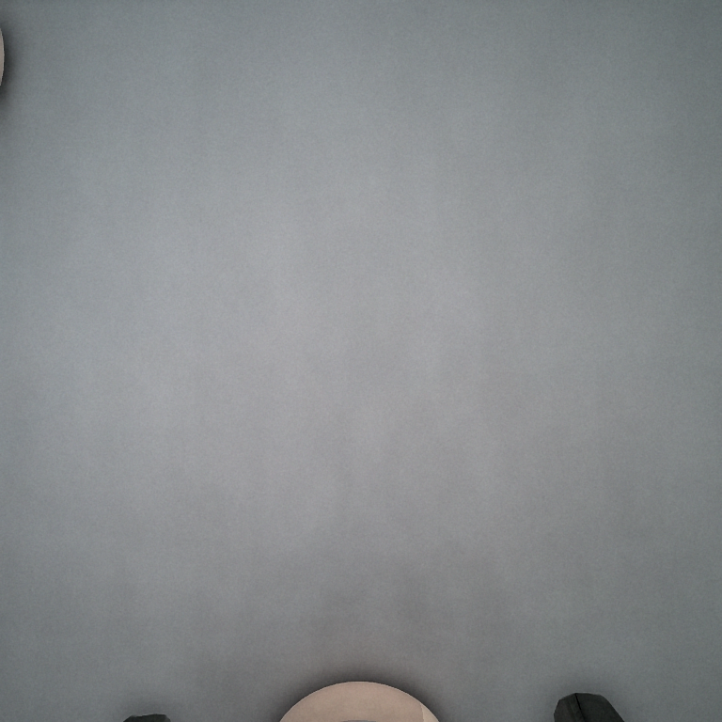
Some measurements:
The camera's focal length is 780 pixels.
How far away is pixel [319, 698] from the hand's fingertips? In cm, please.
1.1 centimetres

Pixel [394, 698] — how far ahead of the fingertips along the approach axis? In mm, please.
8 millimetres

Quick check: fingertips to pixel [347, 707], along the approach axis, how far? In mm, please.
6 millimetres

